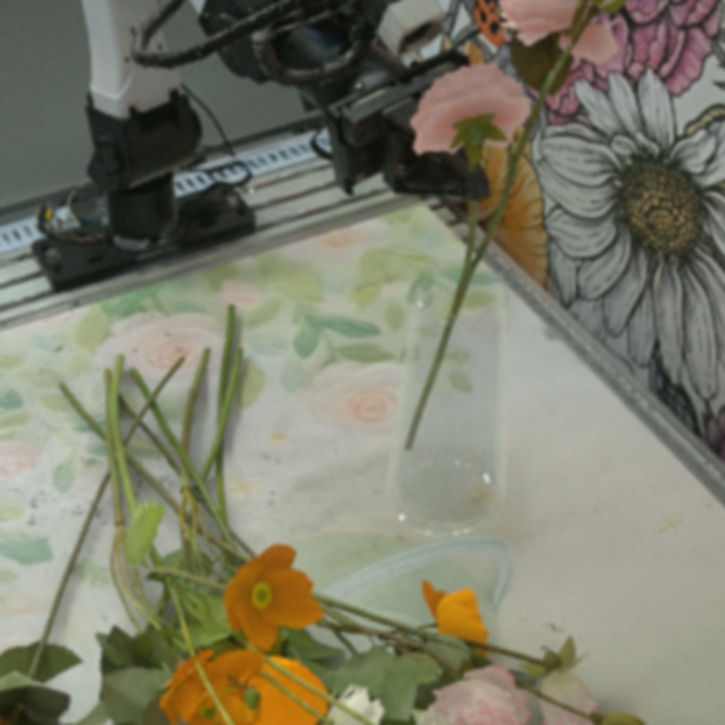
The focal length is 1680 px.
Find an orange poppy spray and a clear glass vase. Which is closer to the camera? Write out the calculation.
Orange poppy spray: pixel (282, 593), depth ≈ 102.2 cm
Clear glass vase: pixel (442, 467), depth ≈ 120.2 cm
Depths: 102.2 < 120.2
Closer: orange poppy spray
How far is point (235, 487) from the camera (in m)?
1.304
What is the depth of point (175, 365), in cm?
138.0
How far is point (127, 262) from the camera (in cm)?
151.0
